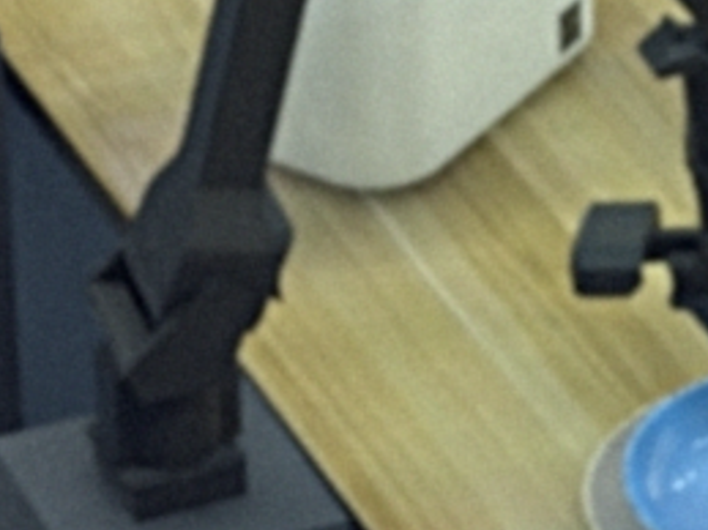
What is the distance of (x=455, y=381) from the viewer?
433.9cm

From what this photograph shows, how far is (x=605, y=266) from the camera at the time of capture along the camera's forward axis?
415.7cm

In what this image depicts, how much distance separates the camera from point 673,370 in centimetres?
434.2

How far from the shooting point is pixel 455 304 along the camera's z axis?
439.9 cm

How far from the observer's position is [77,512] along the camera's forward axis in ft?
13.551

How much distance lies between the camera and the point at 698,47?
13.412 feet

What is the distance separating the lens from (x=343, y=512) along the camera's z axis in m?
4.124

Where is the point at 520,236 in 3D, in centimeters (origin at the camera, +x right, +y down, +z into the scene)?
(9.0, -1.6, 445.1)

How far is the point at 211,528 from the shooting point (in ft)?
13.503

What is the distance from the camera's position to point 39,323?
5.719 meters

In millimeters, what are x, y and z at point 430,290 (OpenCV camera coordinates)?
(41, 14, 4410)
